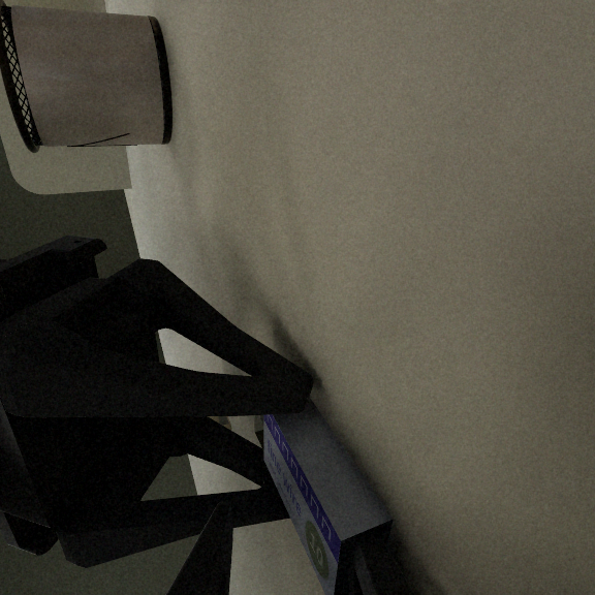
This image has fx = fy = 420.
- Given the gripper's current pointing direction, how far ahead of the fingertips is pixel (260, 501)?
(1) 2.9 centimetres (2) 7.1 centimetres (3) 1.8 centimetres (4) 4.5 centimetres
- 3
- Checking alignment with the cup: does the arm go left or right?
(1) left (2) right
- 1
- image from the wrist: is it up or down to get on the cup
(1) up (2) down
- 1
- From the jaws, how far left or right is pixel (260, 501)? Report lengths in centimetres.
- left by 0.9 centimetres
- How far must the end effector move forward until its tips are level with the cup?
(1) 21.2 centimetres (2) 223.2 centimetres (3) 101.9 centimetres (4) 46.5 centimetres
- 1
